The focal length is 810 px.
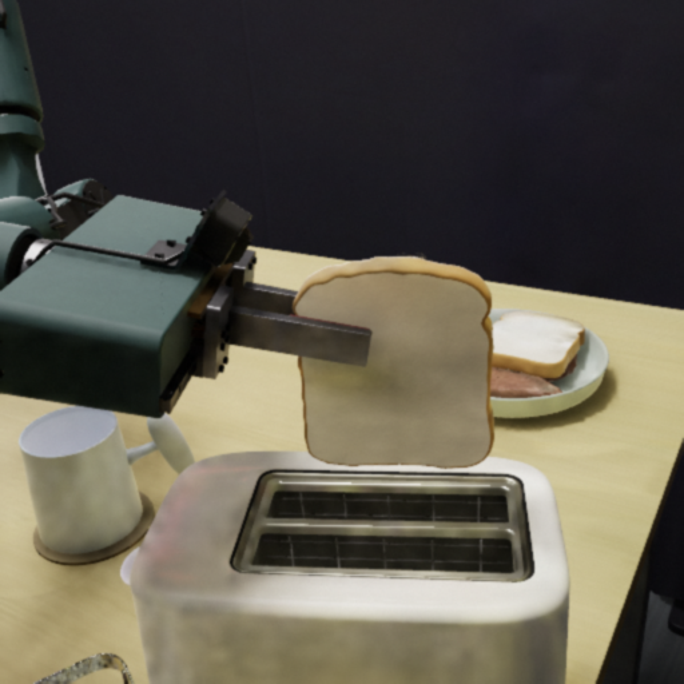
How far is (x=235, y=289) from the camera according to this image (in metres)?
0.408

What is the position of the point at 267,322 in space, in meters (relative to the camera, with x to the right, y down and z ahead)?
(-0.035, -0.009, 0.382)

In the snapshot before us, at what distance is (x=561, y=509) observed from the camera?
67.3 cm

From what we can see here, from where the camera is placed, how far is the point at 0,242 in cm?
38.8

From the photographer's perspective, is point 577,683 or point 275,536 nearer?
point 275,536

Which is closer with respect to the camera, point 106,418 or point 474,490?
point 474,490

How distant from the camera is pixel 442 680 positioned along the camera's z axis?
0.381 meters

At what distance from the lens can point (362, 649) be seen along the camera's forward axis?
378mm

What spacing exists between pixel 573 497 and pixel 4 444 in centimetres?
55.5

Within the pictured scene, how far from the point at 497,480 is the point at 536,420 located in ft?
1.183

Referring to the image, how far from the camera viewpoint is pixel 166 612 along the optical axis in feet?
1.270

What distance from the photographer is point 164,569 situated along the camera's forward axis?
1.317 feet

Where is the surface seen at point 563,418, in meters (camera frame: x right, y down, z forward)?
(0.217, 0.075, 0.795)

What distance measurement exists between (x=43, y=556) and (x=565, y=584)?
452mm

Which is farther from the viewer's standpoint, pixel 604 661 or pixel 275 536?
pixel 604 661

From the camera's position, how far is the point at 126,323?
33.2 cm

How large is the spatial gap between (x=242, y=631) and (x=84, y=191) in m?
0.422

